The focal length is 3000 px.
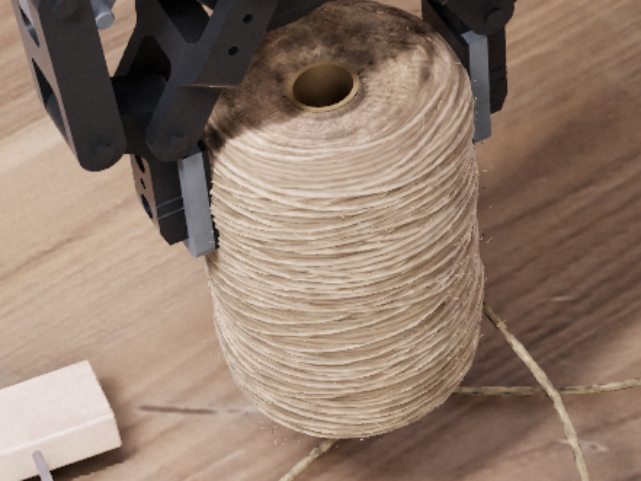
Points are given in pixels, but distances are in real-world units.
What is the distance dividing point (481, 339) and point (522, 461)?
4.5cm

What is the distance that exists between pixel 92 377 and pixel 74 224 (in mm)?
77

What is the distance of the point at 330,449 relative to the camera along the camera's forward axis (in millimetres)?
825

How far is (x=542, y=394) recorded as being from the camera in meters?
0.83

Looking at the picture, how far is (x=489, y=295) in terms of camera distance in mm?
858

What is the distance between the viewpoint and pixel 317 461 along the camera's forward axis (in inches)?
32.37

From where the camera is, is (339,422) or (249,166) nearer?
(249,166)

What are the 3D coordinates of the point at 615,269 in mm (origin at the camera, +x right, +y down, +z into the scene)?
(85, 8, 861)

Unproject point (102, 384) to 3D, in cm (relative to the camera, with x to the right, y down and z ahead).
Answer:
(-6.1, 4.1, 84.6)

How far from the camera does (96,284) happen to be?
872 millimetres

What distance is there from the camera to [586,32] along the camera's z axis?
3.042 feet

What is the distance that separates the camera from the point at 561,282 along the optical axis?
0.86m

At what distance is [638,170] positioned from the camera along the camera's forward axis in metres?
0.89

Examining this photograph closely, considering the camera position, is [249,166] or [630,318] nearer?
[249,166]

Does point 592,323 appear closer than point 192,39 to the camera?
No

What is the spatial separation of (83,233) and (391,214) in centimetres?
19.7
